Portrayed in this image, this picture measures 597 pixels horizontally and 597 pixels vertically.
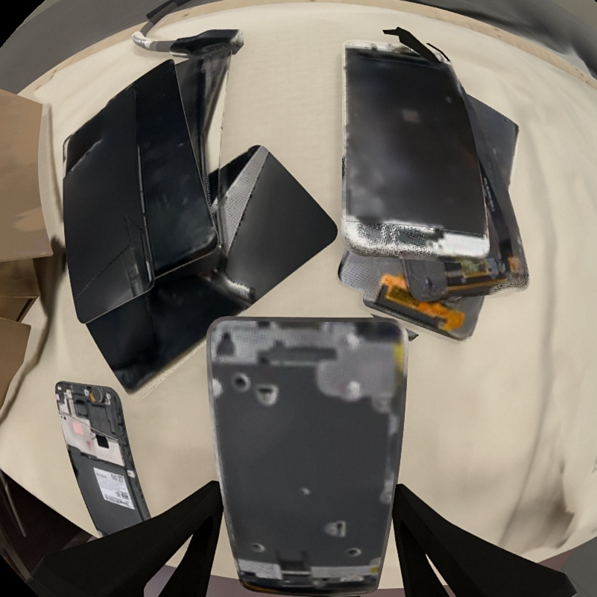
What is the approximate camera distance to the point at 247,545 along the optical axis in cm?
9.1

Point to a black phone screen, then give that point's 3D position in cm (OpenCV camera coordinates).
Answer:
(389, 159), at (4.4, -7.0, 12.3)

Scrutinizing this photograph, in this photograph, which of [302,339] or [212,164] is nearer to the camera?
[302,339]

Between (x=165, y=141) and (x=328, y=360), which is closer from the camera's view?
(x=328, y=360)

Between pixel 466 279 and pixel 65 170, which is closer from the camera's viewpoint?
pixel 466 279

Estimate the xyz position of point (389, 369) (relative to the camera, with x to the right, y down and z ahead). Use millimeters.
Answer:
(31, 24, 90)

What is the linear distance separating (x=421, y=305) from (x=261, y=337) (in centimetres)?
7.8

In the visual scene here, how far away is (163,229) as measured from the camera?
0.13 metres

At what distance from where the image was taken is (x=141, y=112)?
0.14 m

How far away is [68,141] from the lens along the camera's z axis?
0.15 m

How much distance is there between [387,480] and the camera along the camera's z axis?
8.8 cm

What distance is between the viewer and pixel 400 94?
125 mm

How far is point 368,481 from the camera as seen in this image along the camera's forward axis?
0.09 metres

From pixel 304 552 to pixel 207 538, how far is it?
46mm

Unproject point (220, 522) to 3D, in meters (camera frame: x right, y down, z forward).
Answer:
(-0.033, 0.089, 0.084)

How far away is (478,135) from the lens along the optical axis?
0.12 m

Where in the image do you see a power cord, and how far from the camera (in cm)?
[209, 38], 13.7 cm

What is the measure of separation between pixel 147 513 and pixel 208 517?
4.53 inches

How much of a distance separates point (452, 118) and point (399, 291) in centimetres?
10.8
